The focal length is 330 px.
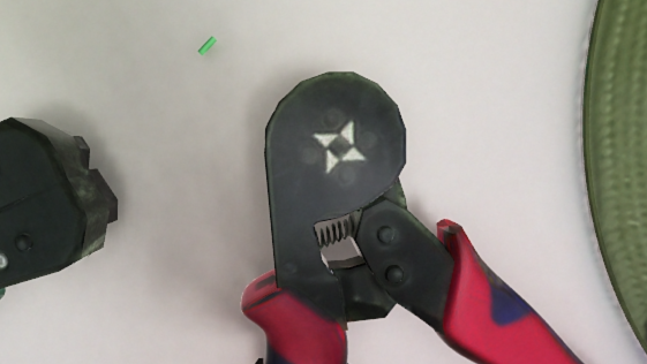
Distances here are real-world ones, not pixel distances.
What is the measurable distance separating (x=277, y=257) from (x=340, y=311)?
2.7 cm

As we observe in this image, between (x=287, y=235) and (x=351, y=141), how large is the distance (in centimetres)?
3.4

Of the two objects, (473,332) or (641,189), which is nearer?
(473,332)

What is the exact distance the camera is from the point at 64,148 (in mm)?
97

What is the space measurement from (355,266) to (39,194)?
103 millimetres

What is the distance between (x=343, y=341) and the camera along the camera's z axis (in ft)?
0.360

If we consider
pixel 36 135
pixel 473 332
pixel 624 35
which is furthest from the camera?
pixel 624 35

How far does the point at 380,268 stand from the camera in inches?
4.33

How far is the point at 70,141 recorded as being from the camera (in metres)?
0.102

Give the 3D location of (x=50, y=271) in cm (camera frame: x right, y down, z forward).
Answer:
(-8.8, 2.9, 9.6)

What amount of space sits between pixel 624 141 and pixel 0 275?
0.231 metres

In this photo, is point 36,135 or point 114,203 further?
point 114,203

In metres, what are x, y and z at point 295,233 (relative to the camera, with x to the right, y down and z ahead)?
(-0.009, 0.015, 0.102)

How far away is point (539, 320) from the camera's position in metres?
0.121

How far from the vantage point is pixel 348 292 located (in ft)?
0.367

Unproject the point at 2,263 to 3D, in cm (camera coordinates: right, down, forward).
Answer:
(-10.2, 2.6, 9.3)

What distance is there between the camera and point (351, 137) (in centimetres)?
10.0

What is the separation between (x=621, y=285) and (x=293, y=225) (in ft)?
0.461

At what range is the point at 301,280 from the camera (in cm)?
10.5

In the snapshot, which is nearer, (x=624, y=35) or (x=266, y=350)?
(x=266, y=350)

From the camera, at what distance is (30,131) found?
0.091 meters

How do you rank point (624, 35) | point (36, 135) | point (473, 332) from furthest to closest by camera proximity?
point (624, 35) → point (473, 332) → point (36, 135)

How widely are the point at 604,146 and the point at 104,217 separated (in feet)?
0.626
